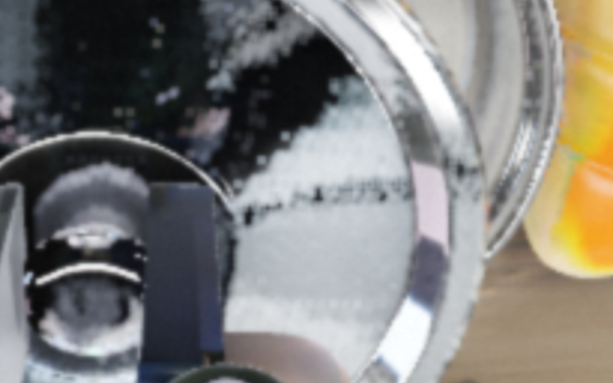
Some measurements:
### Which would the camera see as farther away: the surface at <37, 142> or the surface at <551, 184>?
The surface at <551, 184>

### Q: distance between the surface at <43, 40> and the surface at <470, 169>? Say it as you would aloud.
Fifty-four millimetres

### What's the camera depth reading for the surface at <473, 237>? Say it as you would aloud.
One hundred fifty-two millimetres

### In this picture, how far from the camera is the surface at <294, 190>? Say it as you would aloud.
One hundred forty-eight millimetres

